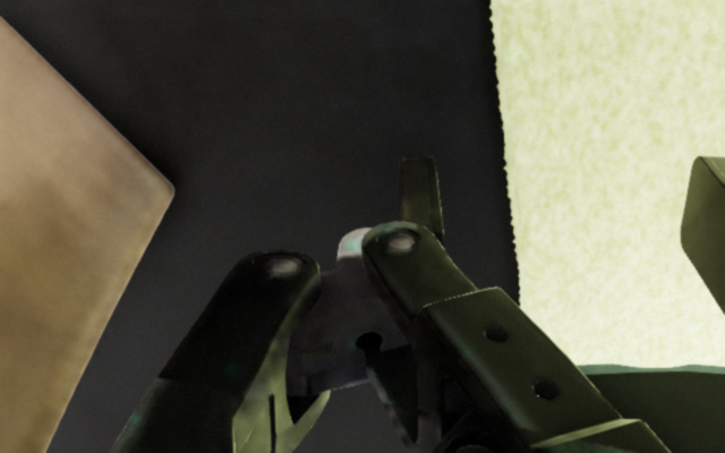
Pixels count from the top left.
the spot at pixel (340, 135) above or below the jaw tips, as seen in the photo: above
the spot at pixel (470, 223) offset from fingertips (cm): left 1.5, then down 2.9, then forward 3.5
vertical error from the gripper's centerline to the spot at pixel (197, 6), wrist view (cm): up 3.1
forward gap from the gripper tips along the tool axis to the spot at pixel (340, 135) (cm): 3.4
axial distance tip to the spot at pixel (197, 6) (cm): 3.4
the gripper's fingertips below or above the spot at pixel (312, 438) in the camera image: above
